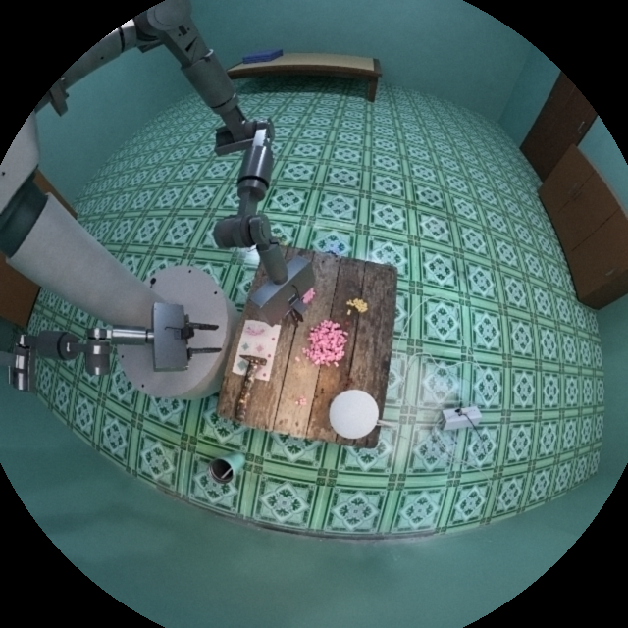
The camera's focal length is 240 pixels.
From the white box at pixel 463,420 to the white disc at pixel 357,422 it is 845 millimeters.
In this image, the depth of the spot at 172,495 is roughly 752 millimeters.
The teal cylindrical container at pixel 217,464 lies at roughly 714 millimeters from the camera.
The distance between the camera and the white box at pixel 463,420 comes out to 846 millimeters.
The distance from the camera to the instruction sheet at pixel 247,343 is 719 millimeters.
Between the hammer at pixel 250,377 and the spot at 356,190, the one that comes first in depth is the hammer at pixel 250,377.
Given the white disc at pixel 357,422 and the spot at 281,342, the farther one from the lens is the spot at 281,342.
